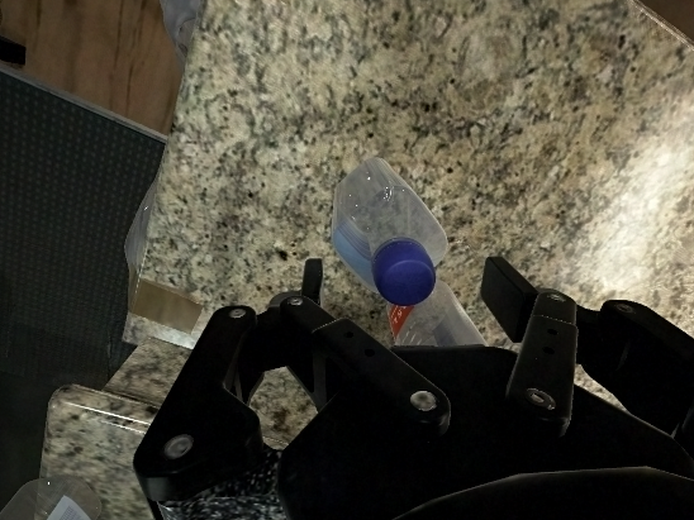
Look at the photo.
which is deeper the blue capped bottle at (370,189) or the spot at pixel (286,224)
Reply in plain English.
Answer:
Of the two, the blue capped bottle at (370,189) and the spot at pixel (286,224), the farther is the spot at pixel (286,224).
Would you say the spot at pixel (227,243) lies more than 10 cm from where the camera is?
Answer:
Yes.
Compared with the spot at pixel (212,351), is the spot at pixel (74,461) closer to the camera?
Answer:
No.
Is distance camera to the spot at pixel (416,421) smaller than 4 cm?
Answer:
No.
